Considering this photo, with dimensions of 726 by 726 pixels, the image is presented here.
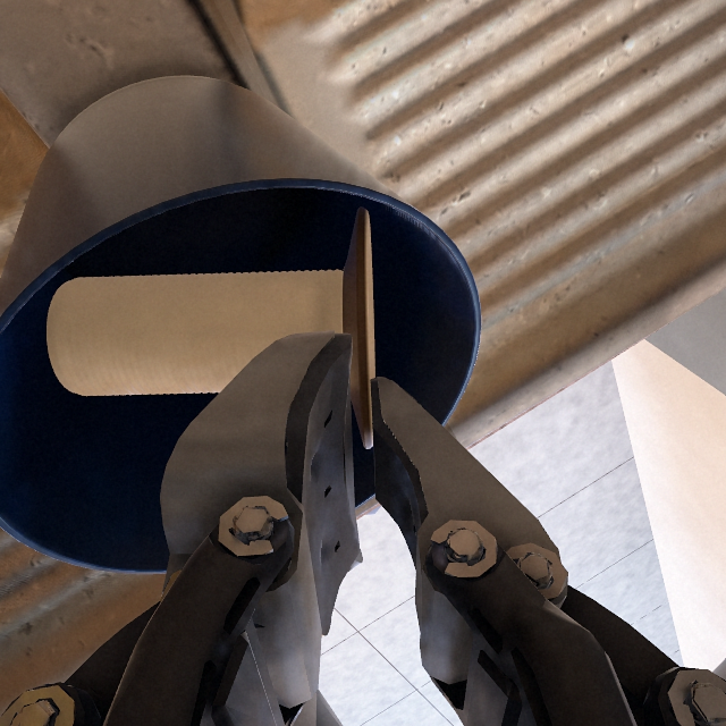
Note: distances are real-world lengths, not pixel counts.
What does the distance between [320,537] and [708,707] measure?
63 mm

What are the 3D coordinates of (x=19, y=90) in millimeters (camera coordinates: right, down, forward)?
(-116, -92, 209)

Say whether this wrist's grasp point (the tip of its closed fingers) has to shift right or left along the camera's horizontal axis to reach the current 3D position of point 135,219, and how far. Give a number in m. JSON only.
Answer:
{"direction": "left", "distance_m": 0.039}

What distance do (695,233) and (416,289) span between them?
0.932 feet

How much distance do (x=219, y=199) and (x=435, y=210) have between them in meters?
0.14

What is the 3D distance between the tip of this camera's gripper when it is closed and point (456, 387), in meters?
0.03

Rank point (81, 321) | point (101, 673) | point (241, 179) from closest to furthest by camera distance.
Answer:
point (101, 673) → point (241, 179) → point (81, 321)

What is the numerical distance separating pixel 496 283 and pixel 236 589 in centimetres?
31.7

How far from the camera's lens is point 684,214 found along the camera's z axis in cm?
37.5

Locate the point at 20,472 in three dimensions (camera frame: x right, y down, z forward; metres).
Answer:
(-0.079, 0.025, 0.143)

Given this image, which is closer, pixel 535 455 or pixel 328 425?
pixel 328 425

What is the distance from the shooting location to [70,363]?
0.452 ft

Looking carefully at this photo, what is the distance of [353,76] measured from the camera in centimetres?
32.8

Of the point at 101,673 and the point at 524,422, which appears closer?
the point at 101,673

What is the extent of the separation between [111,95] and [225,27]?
0.230 ft

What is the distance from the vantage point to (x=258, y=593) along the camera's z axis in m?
0.07

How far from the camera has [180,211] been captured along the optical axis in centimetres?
24.3

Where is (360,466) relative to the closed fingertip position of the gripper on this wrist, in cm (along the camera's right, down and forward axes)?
(-0.1, 2.5, 3.9)

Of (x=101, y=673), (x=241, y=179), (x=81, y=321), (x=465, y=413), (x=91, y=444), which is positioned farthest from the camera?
(x=465, y=413)

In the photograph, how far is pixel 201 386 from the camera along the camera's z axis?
0.14 metres

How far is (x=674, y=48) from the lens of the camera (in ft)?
1.15

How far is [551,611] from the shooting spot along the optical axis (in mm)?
71

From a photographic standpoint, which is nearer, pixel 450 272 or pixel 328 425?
pixel 328 425

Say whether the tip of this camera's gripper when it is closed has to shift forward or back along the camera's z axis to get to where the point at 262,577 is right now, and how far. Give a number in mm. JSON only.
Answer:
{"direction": "back", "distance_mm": 58}

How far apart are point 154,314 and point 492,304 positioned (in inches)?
10.25

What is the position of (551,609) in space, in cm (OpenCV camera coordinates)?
(2.2, 2.9, 7.2)

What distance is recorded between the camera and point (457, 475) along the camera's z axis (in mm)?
100
